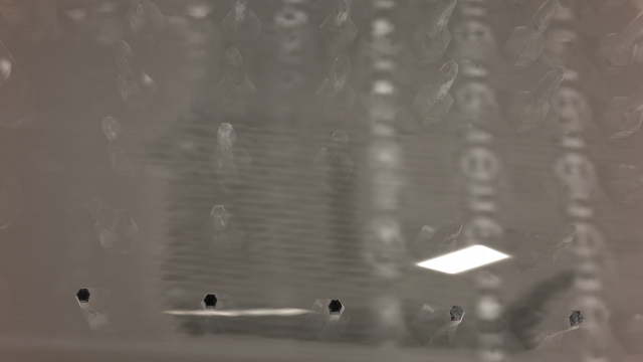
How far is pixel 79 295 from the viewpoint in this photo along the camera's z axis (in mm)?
63

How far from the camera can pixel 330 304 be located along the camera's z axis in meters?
0.064

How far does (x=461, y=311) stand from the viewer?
0.065m

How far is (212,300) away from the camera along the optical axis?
0.210 ft

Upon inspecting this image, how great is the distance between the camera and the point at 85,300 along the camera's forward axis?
0.207ft

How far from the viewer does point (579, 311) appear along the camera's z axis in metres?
0.066

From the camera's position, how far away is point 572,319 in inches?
2.59

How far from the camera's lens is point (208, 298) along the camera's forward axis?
64 mm
